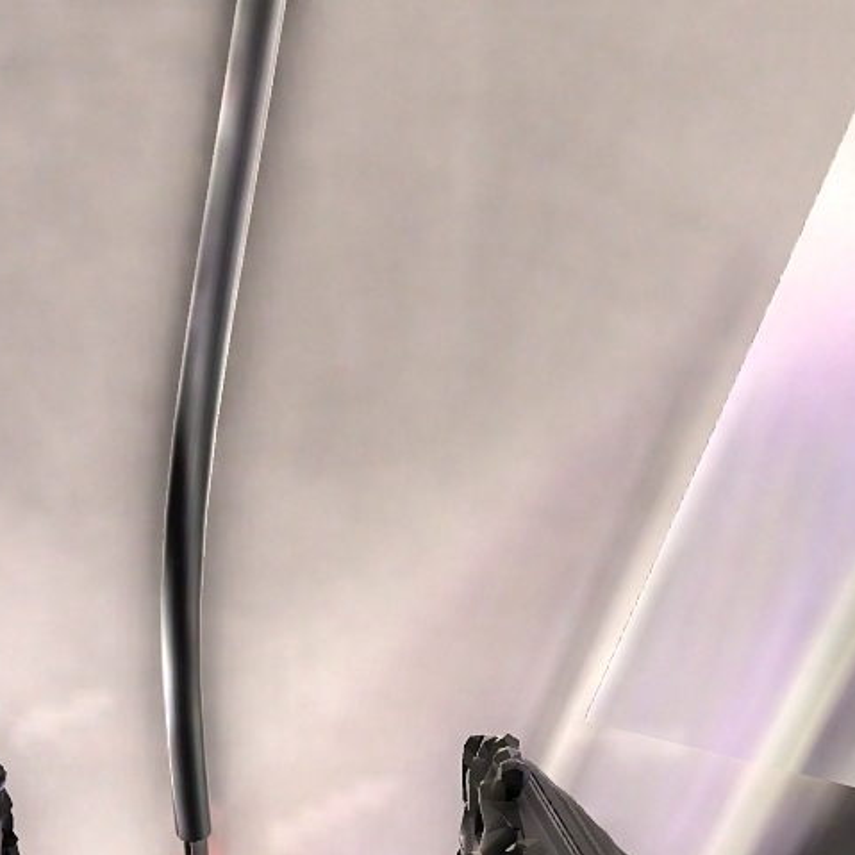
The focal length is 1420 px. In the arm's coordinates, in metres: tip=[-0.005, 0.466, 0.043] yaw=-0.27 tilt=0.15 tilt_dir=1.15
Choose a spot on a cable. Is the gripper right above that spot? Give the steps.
Cable: at (250, 49)
Where the gripper would land: (230, 636)
Error right in the image ≈ 0.000 m
Error up in the image ≈ 0.048 m
Image right, in the arm's axes = (cos(yaw), sin(yaw)) = (cos(-0.27), sin(-0.27)) = (0.964, -0.267)
Image up, in the arm's axes = (-sin(yaw), cos(yaw)) = (0.267, 0.964)
Move = error right * image right + error up * image up = 0.000 * (0.964, -0.267) + 0.048 * (0.267, 0.964) = (0.013, 0.046) m
Target = tip + move = (-0.005, 0.466) + (0.013, 0.046) = (0.008, 0.512) m
Distance to move = sqrt(0.013^2 + 0.046^2) = 0.048 m
Lined up (within 0.02 m)? 0.048 >= 0.02, so no
